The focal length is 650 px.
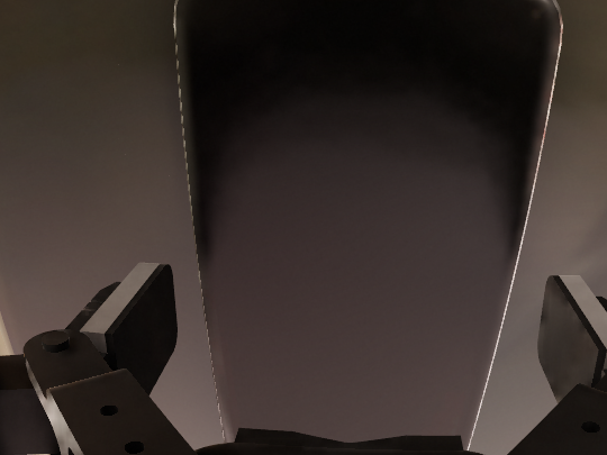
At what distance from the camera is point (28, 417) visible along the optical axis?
0.336 feet

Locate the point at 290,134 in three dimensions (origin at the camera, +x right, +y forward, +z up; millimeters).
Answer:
(-3, 135, 19)

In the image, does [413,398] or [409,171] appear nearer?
[409,171]

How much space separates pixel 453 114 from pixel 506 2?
1.01 inches

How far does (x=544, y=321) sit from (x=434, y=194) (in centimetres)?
3.9

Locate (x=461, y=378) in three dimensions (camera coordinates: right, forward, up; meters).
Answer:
(0.043, 0.173, -0.042)

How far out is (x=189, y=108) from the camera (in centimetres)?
13.3

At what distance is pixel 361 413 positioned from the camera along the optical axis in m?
0.18

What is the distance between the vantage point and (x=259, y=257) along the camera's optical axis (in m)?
0.15

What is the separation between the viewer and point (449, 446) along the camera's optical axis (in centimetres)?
8.4

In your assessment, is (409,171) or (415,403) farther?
(415,403)

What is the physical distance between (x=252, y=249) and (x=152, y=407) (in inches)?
2.93

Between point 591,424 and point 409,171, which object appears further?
point 409,171

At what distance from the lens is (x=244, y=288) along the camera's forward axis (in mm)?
160

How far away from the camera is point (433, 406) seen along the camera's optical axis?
0.592 ft

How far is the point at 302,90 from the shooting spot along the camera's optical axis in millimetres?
128

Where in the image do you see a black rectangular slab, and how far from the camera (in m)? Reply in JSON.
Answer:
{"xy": [345, 275], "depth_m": 0.155}
